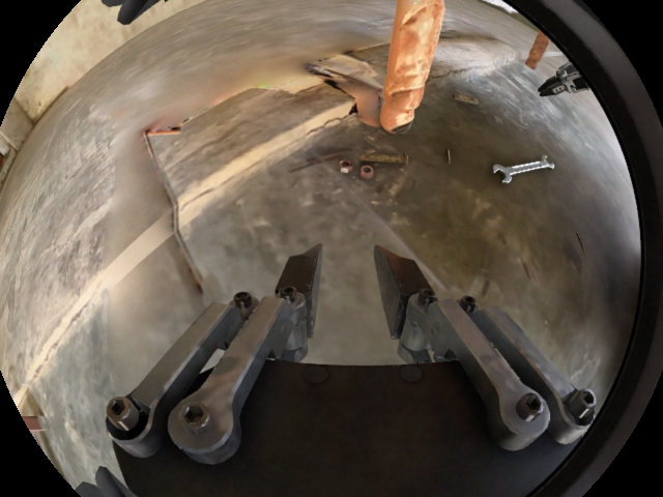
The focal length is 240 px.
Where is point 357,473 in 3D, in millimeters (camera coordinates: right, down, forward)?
(4, 33, 25)

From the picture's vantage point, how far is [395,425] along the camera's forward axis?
3.3cm

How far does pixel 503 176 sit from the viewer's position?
0.998 feet

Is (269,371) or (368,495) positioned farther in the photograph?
(269,371)

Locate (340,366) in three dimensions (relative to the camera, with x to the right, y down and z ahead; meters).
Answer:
(0.002, 0.024, 0.046)

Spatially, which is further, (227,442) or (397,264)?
(397,264)

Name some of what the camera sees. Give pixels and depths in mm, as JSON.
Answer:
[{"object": "silver open end wrench", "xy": [511, 171], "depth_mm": 304}, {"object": "rusty bolt", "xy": [387, 157], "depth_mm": 299}]

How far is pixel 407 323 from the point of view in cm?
7.0

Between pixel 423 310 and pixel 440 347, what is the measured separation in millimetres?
14

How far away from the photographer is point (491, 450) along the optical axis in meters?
0.024

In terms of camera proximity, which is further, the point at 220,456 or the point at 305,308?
the point at 305,308

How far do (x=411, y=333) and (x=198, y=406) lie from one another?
61mm

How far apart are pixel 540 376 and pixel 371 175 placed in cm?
29.2

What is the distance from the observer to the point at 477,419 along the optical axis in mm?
31

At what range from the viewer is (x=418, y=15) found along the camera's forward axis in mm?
158

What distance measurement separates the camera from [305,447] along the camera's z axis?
0.029 meters

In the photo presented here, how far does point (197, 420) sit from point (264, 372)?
0.018 metres

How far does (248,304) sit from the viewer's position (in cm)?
6.4
